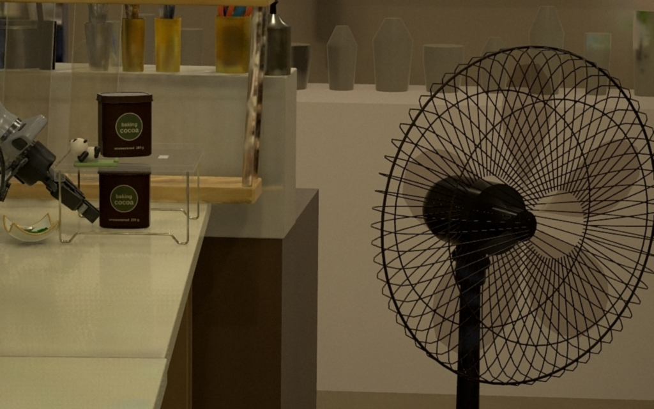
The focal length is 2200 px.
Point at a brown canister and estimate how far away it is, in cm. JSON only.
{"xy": [121, 128], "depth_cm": 396.8}
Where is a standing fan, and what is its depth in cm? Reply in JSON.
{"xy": [494, 280], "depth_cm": 414.4}
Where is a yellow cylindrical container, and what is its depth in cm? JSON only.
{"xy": [170, 62], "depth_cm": 450.5}
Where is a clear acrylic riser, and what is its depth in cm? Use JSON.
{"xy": [191, 156], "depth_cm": 399.9}
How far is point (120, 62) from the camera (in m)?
4.615
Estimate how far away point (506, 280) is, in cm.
404.8
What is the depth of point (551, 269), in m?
4.093
